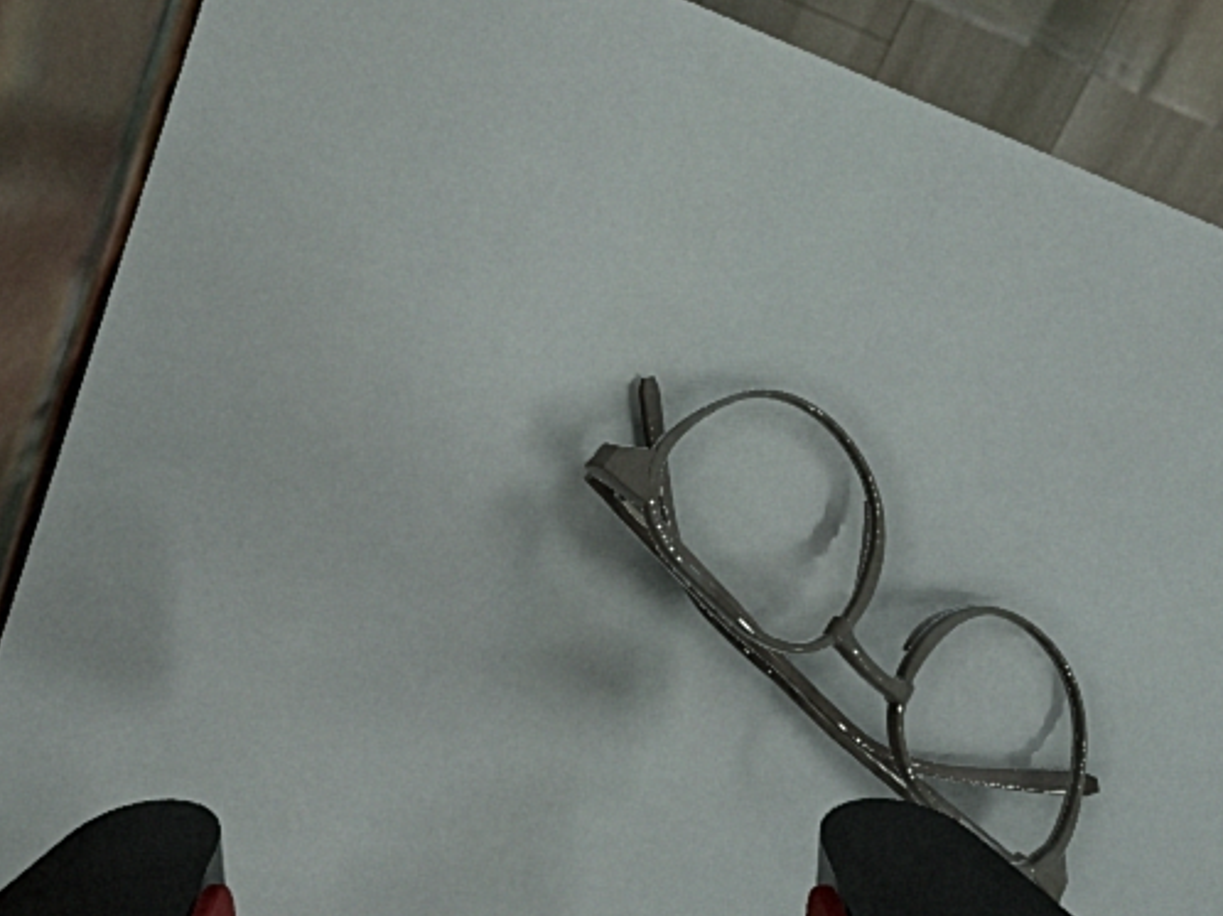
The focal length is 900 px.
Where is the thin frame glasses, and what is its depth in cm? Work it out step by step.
Position in the image: (806, 519)
Edge pixels: (638, 387), (1075, 829)
Size in the image = sqrt((1075 - 638)^2 + (829 - 387)^2) = 622 px
Physical size ≈ 13.9 cm
Distance from the camera = focal length * physical size / size in the image = 900 * 13.9 / 622 = 20.1 cm
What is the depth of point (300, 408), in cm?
21.6
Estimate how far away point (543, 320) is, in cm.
20.7
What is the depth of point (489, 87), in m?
0.199
